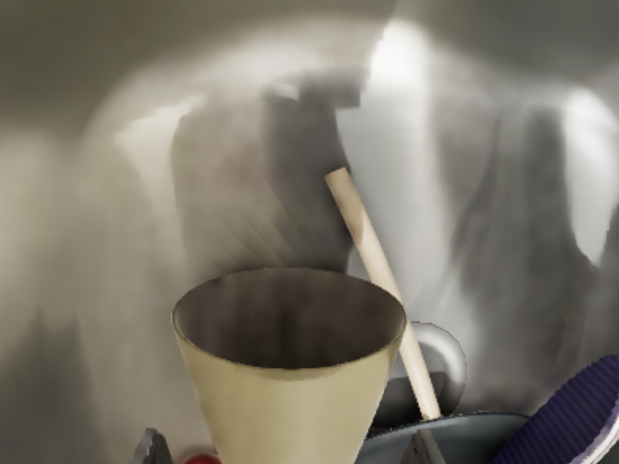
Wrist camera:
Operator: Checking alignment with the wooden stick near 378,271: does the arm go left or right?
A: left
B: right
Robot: B
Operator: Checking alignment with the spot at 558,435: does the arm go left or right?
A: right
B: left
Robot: A
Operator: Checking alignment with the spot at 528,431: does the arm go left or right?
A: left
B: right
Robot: B
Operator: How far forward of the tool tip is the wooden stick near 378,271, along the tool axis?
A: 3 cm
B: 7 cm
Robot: B
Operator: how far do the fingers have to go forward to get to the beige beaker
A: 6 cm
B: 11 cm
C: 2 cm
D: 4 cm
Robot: A
